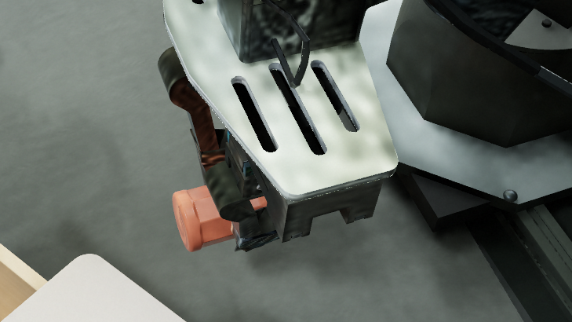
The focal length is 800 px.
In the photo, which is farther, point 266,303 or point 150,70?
point 150,70

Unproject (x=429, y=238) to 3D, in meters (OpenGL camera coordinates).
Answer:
(0.083, -0.045, -0.461)

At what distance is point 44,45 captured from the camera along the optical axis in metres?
0.543

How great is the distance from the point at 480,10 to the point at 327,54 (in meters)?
0.060

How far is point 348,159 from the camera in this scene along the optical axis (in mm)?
263

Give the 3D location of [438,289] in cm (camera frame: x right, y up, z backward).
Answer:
(8.4, -7.1, -44.0)

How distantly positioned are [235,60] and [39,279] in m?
0.118

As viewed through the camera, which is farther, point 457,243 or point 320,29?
point 457,243

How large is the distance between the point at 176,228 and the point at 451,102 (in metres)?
0.175

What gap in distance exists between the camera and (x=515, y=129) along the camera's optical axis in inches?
18.21

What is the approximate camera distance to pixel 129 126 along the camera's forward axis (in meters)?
0.502

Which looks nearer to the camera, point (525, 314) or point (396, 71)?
point (525, 314)

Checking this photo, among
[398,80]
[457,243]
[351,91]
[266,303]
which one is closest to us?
[351,91]

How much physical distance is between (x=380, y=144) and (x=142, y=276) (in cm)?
20.9

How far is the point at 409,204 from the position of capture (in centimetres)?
47.6

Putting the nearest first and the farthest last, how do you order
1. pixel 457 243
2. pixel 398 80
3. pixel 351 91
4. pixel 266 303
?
pixel 351 91 → pixel 266 303 → pixel 457 243 → pixel 398 80

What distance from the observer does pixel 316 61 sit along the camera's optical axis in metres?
0.292

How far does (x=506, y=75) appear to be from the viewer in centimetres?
43.7

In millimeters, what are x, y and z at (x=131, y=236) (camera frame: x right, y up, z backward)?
(-86, -42, -451)

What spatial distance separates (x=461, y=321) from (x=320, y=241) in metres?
0.090

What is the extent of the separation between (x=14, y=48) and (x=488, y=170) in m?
0.317

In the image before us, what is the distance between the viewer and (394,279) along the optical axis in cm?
44.2

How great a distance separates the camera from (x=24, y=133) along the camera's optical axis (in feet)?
1.617
